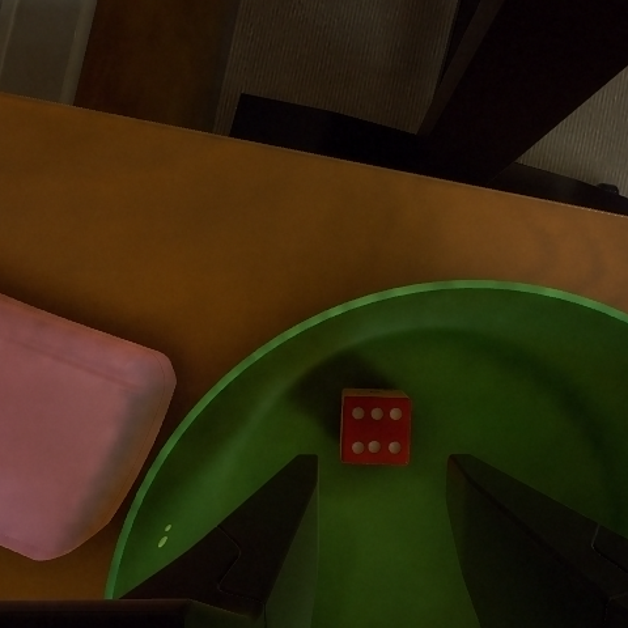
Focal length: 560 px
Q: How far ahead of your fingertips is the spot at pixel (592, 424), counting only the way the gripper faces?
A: 2.6 centimetres
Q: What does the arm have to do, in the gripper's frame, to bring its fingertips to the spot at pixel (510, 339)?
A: right: 3.1 centimetres, up: 2.2 centimetres, forward: 2.4 centimetres
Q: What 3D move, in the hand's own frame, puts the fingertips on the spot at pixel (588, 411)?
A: right: 5.2 centimetres, up: 0.3 centimetres, forward: 2.6 centimetres
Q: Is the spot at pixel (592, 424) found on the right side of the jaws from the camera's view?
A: yes
